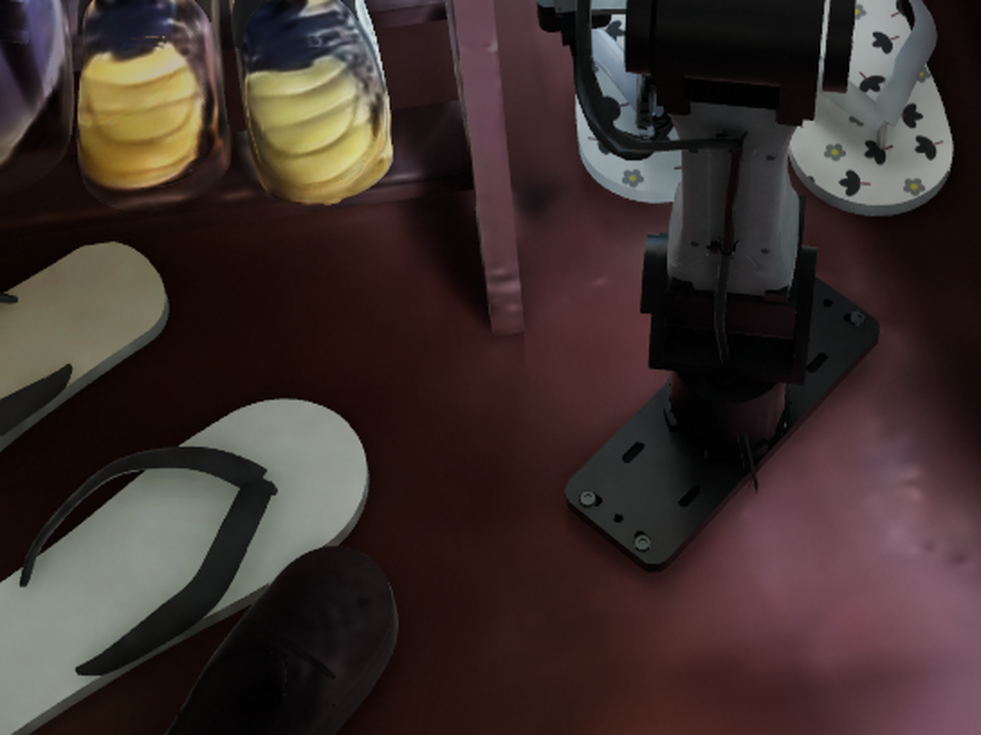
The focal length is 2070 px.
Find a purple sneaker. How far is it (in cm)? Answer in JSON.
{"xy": [22, 92], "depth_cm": 112.4}
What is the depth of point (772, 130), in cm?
88.0
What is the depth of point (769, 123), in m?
0.874
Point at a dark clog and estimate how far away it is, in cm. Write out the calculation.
Position in the image: (258, 685)
Endpoints: (229, 633), (342, 724)
Apparent span = √((342 − 229)² + (724 − 633)²) = 145 px
Real span ≈ 7.4 cm
Depth = focal length × real span / apparent span = 2070 × 7.4 / 145 = 105.6 cm
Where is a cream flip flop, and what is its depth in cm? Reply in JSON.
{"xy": [26, 362], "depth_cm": 117.7}
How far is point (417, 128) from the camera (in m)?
1.153
